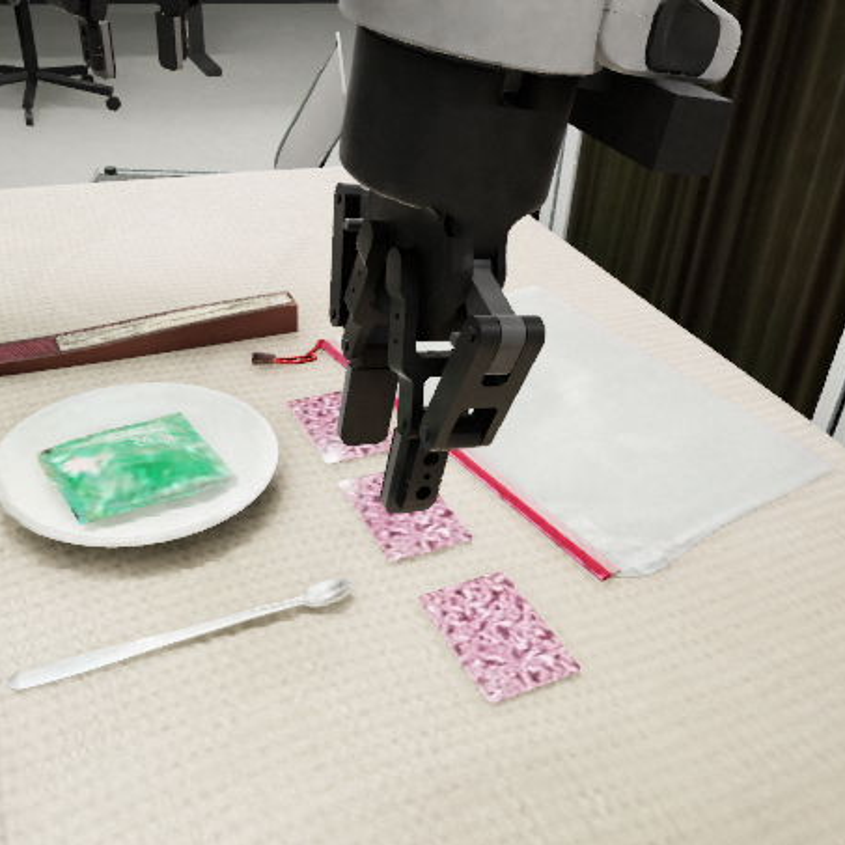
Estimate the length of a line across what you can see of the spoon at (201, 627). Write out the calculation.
True span ≈ 18.5 cm
Opposite edges: (7, 682), (352, 586)
Span in the image = √((352 − 7)² + (682 − 586)²) = 358 px
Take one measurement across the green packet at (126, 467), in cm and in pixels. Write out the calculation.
True span ≈ 10.0 cm
Opposite edges: (56, 487), (208, 445)
Span in the image = √((208 − 56)² + (487 − 445)²) = 158 px
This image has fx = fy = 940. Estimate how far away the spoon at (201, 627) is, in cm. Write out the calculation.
Depth = focal length × true span ÷ span in the image = 940 × 18.5 ÷ 358 = 48.6 cm
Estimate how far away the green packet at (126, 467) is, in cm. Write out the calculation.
Depth = focal length × true span ÷ span in the image = 940 × 10.0 ÷ 158 = 59.5 cm
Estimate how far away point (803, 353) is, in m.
1.02
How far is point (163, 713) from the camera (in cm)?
46.7
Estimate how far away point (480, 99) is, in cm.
28.2
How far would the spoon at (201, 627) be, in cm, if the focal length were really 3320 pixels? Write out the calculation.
Depth = focal length × true span ÷ span in the image = 3320 × 18.5 ÷ 358 = 171.6 cm
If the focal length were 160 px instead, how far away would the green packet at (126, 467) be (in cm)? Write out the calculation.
Depth = focal length × true span ÷ span in the image = 160 × 10.0 ÷ 158 = 10.1 cm
